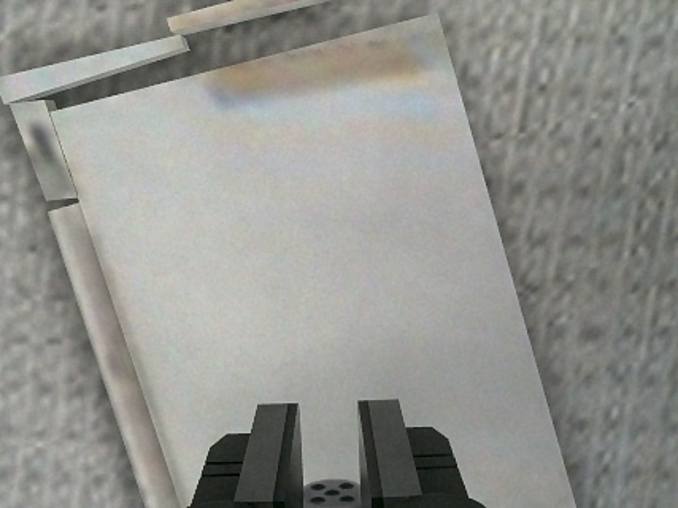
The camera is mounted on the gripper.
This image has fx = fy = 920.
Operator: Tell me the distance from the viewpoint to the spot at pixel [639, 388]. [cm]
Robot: 22.7 cm.
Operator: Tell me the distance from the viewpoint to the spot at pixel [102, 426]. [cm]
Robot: 22.5 cm.
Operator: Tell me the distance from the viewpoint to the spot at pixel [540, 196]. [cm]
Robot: 22.0 cm.
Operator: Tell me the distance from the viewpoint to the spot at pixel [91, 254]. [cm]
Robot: 21.1 cm.
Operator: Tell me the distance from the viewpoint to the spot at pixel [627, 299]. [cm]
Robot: 22.4 cm.
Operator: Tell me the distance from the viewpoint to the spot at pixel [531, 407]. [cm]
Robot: 22.4 cm.
